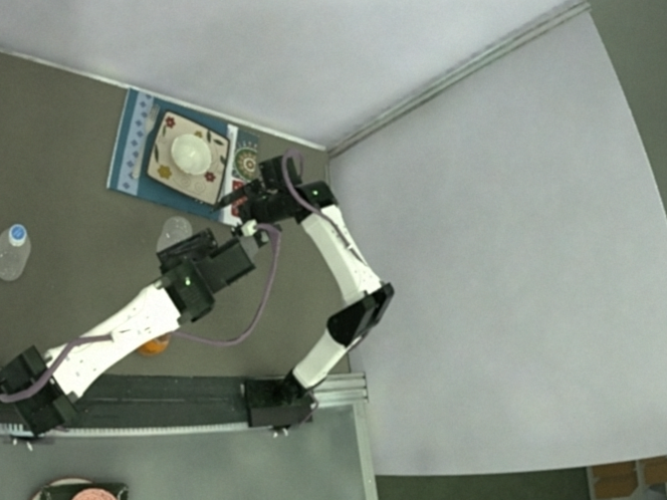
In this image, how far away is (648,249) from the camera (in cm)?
87.1

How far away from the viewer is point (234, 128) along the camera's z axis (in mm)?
1397

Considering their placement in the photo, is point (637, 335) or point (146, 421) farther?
point (146, 421)

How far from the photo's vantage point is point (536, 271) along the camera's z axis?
1.07 meters

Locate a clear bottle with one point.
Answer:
[9, 268]

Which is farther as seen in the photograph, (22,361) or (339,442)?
(339,442)

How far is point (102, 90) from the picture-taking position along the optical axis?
1147 mm

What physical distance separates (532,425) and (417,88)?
976mm

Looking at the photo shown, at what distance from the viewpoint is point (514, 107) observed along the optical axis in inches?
45.75

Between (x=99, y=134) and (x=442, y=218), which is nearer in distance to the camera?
(x=99, y=134)

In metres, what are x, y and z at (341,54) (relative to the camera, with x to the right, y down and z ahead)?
(0.012, -0.506, 1.236)

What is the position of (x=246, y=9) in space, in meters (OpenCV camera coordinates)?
(-0.211, -0.544, 1.048)

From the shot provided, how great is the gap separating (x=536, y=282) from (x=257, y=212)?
633 mm

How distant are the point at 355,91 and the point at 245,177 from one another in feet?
1.31

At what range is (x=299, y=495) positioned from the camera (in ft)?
3.85

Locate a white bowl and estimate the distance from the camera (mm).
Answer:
(195,163), 1253 mm

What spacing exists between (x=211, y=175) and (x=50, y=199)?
1.435 feet

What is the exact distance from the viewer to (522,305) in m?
1.09

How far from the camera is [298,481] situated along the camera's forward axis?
46.75 inches
